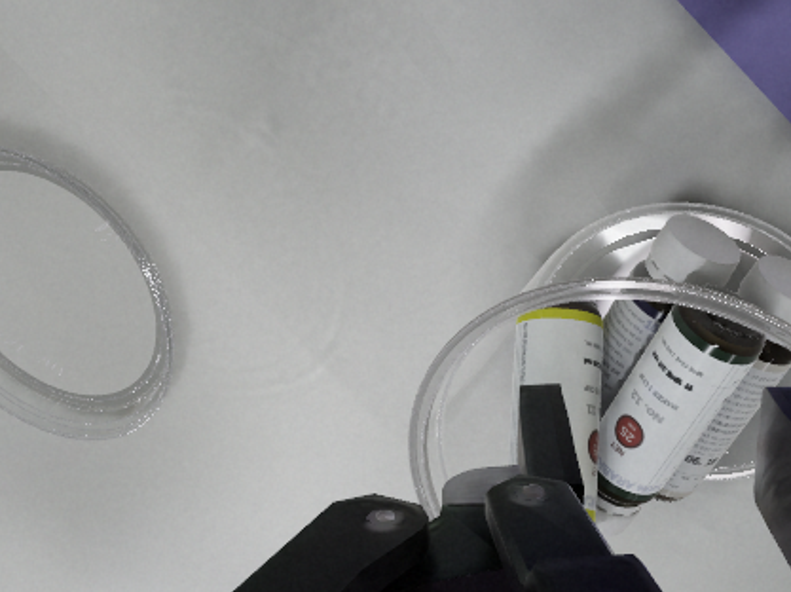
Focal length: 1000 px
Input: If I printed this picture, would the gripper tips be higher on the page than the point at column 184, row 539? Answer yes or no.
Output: Yes.
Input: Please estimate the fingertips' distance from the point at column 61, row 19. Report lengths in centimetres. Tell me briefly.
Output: Something like 24 centimetres.
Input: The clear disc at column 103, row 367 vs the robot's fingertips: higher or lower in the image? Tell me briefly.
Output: In the image, the clear disc at column 103, row 367 appears higher than the robot's fingertips.
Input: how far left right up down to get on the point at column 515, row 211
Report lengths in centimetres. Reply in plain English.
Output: Needs 2 centimetres left and 1 centimetre up to point at the point at column 515, row 211.
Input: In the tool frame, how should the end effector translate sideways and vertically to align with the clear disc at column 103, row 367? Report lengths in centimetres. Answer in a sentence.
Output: In the gripper's frame, pointing the fingers straight at the clear disc at column 103, row 367 calls for a shift of 17 centimetres left and 6 centimetres down.
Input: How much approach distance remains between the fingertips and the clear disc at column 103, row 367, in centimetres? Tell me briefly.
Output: 20 centimetres more.
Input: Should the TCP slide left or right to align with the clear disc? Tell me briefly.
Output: From what I can see, left.
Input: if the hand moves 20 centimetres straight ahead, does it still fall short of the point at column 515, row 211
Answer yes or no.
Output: no
